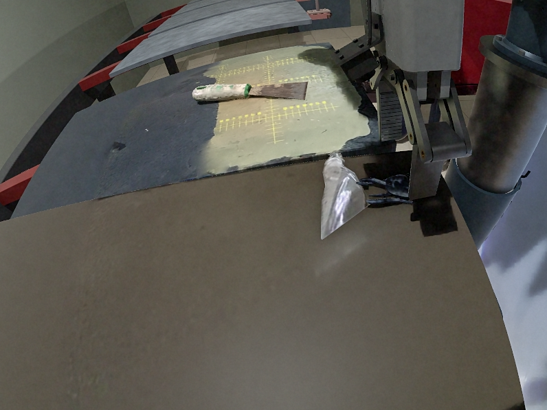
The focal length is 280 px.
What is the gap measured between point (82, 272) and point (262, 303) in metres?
0.22

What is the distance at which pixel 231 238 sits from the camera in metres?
0.26

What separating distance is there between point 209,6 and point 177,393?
6.204 feet

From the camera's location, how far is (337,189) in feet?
0.85

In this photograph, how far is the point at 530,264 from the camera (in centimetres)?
59.9

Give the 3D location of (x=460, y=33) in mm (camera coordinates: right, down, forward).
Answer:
(102, -98, 114)

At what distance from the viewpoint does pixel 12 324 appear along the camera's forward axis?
23.9 centimetres

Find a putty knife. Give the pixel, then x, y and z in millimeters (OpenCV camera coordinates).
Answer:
(216, 89), at (-108, -212, 489)

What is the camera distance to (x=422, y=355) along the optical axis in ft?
0.54

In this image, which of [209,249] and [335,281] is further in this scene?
[209,249]

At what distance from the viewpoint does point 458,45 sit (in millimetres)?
120

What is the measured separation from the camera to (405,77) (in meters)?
0.16

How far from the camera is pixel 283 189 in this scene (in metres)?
0.29

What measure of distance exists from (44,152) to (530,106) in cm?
139.1

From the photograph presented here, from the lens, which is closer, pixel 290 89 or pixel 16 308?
pixel 16 308

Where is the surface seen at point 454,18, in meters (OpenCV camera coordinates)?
(0.096, -0.104, 0.108)

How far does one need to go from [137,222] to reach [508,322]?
1153 millimetres
